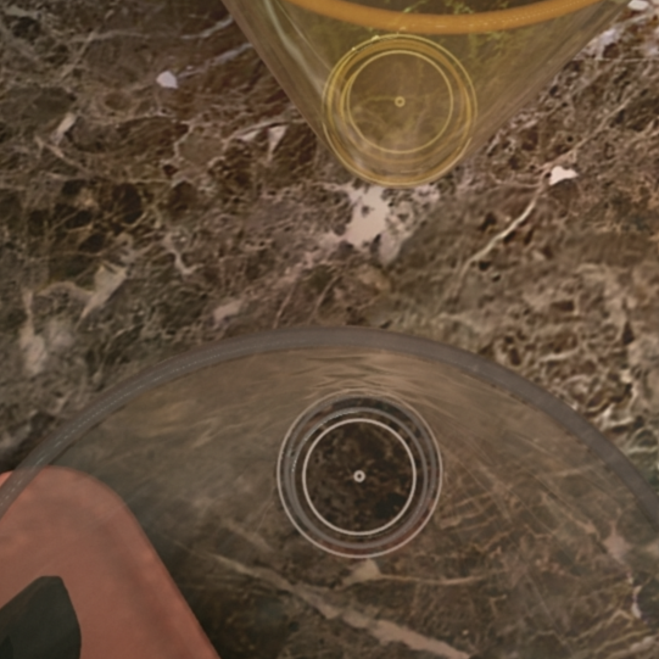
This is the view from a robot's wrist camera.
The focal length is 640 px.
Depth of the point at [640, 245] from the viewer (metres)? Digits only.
0.203

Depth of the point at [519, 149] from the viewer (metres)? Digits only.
0.206

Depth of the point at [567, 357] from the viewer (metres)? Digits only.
0.204

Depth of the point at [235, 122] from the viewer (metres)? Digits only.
0.213

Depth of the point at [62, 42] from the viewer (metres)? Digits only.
0.218

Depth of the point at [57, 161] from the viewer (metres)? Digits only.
0.217

